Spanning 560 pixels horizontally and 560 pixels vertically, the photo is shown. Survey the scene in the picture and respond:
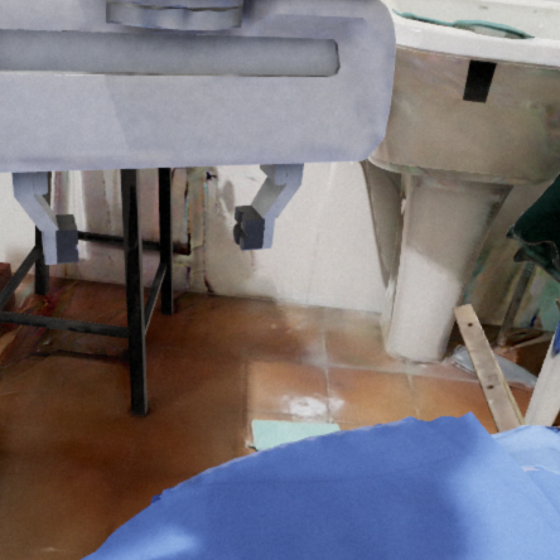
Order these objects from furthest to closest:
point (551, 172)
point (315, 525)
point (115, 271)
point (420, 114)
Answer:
point (115, 271) > point (551, 172) > point (420, 114) > point (315, 525)

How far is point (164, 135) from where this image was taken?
280mm

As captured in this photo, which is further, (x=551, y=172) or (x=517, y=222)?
(x=551, y=172)

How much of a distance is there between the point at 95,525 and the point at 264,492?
778 mm

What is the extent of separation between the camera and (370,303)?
1.93 m

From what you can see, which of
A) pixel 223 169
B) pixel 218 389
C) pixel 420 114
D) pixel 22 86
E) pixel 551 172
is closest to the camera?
pixel 22 86

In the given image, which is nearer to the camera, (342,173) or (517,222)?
(517,222)

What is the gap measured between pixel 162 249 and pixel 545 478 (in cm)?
124.3

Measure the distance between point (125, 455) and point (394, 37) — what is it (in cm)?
120.4

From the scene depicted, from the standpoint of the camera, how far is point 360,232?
5.981ft

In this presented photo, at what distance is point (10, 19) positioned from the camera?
0.789 feet

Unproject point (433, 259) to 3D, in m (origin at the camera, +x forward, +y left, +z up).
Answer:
(1.618, -0.353, 0.048)

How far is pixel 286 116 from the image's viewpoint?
0.972 ft

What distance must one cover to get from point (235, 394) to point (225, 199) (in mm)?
517

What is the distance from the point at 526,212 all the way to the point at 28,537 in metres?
1.08

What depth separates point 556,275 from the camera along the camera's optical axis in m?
1.37

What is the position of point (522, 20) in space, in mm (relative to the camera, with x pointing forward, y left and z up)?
(1506, -518, 555)

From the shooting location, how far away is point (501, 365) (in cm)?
173.8

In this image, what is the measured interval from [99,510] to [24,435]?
25.1 centimetres

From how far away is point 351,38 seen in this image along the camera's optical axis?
0.947 feet

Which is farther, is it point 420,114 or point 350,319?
point 350,319

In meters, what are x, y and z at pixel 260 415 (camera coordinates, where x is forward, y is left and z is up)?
(1.507, 0.043, -0.296)

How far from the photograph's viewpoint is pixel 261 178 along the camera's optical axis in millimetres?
1749
